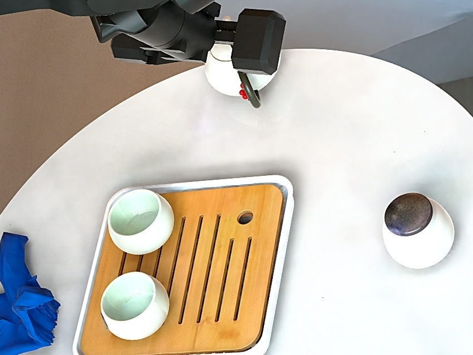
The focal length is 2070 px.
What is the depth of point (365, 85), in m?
2.119
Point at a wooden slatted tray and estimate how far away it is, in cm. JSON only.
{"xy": [235, 202], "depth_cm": 205.2}
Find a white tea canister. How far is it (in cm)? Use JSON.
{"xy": [406, 248], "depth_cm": 192.0}
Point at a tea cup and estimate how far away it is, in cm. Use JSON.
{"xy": [133, 211], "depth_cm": 207.5}
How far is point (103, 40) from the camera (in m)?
1.980
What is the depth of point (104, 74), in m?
3.343
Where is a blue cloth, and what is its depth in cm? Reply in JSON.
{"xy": [31, 318], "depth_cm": 203.5}
